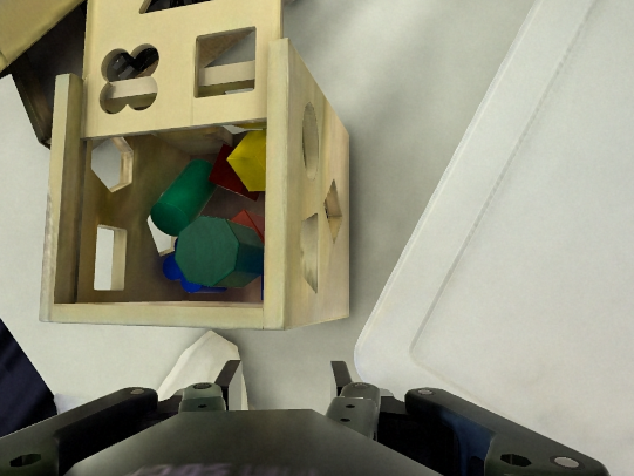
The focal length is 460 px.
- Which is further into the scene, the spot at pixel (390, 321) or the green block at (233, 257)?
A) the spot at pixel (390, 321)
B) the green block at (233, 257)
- B)
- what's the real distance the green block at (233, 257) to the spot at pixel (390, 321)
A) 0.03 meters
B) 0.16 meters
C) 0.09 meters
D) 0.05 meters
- C)
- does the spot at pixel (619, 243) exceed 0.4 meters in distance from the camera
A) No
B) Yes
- A)
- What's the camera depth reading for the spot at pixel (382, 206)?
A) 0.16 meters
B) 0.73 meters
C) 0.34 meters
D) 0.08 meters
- C)
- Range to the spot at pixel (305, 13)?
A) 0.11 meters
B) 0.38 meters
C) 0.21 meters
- B)
